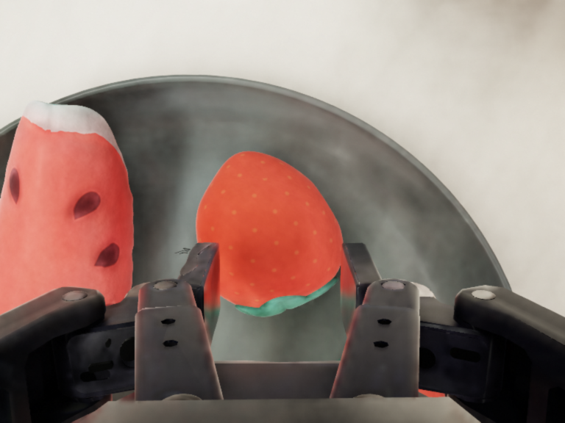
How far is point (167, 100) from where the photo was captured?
22.5 cm

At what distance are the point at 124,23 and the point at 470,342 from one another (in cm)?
19.4

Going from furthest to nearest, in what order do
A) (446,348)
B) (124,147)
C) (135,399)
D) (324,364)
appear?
(124,147) → (446,348) → (324,364) → (135,399)

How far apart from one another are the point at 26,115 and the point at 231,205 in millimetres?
73

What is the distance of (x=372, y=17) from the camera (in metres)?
0.250

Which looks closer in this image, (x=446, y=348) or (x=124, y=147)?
(x=446, y=348)

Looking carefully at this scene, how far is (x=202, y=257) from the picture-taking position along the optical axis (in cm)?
16.2

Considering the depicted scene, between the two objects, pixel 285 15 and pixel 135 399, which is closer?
pixel 135 399

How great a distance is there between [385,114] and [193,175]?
0.083 m

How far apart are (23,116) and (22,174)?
1.9cm

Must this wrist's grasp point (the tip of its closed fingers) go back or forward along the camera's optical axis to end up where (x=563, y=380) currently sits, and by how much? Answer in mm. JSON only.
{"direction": "back", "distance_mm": 77}

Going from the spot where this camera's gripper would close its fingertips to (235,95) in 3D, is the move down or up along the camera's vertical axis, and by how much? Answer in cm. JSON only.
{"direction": "up", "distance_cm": 6.1}

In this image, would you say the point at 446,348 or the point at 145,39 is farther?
the point at 145,39

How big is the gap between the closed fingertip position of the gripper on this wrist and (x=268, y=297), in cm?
2.8

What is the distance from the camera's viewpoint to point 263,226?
19.4 centimetres

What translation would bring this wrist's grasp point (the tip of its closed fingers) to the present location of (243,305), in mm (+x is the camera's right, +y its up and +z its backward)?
(-13, -15, -31)

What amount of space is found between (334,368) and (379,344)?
0.037 ft

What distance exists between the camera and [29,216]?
19.4 cm

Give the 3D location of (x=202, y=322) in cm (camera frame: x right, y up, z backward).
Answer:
(-1.4, -2.0, -10.7)

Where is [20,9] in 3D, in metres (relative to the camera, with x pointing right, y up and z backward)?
(-0.108, 0.083, -0.250)

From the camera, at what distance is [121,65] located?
0.821 feet

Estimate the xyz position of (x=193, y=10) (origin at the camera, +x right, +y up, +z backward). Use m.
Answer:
(-0.037, 0.083, -0.250)

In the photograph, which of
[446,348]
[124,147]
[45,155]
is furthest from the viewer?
[124,147]

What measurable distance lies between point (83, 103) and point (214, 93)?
47 millimetres

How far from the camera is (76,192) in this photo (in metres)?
0.196

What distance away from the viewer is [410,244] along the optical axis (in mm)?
241

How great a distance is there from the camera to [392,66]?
250 mm
